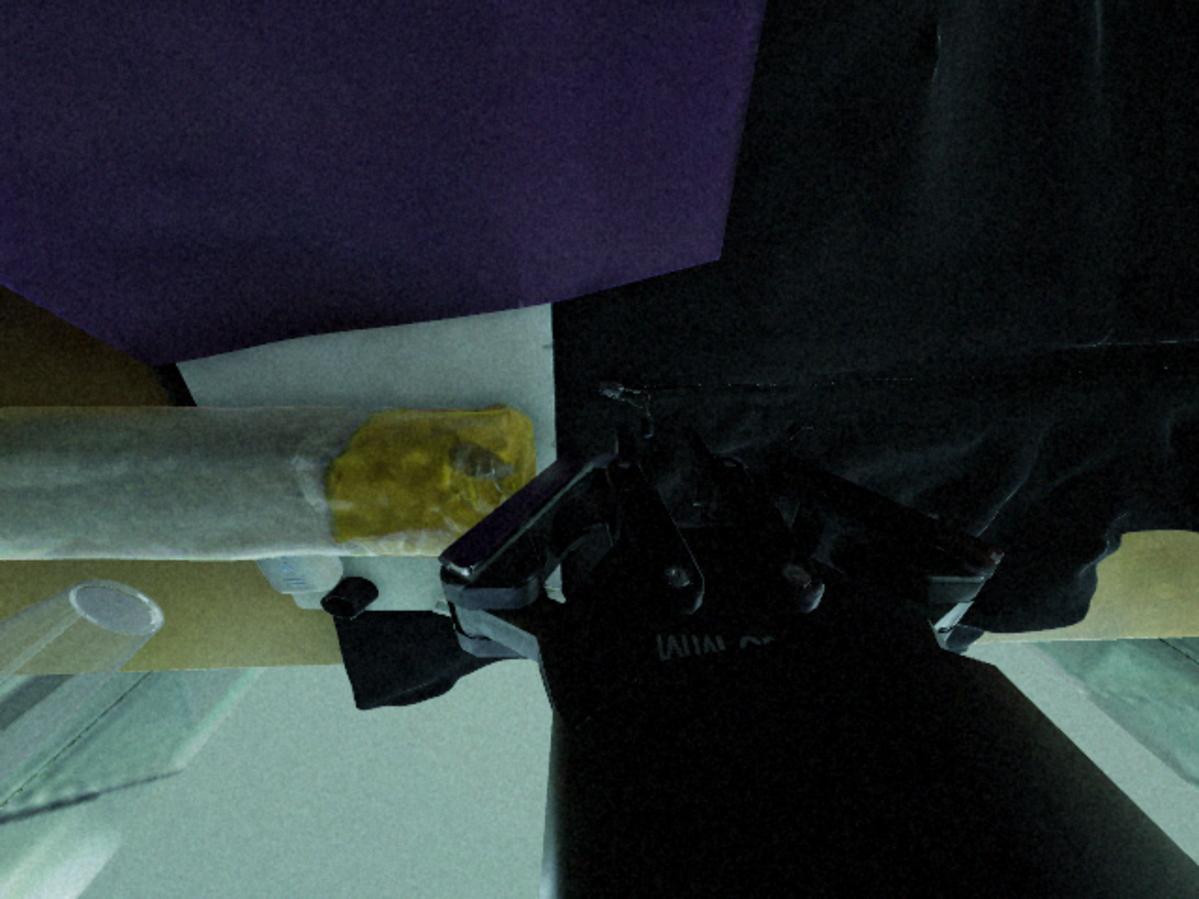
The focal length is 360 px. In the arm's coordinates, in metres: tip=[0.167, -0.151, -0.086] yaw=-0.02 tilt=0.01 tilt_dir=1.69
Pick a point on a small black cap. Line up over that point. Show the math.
Small black cap: pixel (351, 592)
Going straight down, the gripper lands at: (648, 430)
Offset right in the picture ≈ -0.194 m
Offset up in the picture ≈ -0.123 m
Picture right, in the arm's axes = (cos(yaw), sin(yaw)) = (cos(-0.02), sin(-0.02)) = (1.000, -0.020)
Picture up, in the arm's axes = (-sin(yaw), cos(yaw)) = (0.020, 1.000)
Move = offset right · picture right + offset up · picture up = -0.194 · (1.000, -0.020) + (-0.123) · (0.020, 1.000) = (-0.196, -0.119) m
Goal = tip + move = (0.167, -0.151) + (-0.196, -0.119) = (-0.029, -0.270) m
Length of the move = √((-0.196)² + (-0.119)²) = 0.229 m
Lined up before the move (within 0.02 m)? 0.229 ≥ 0.02, so no
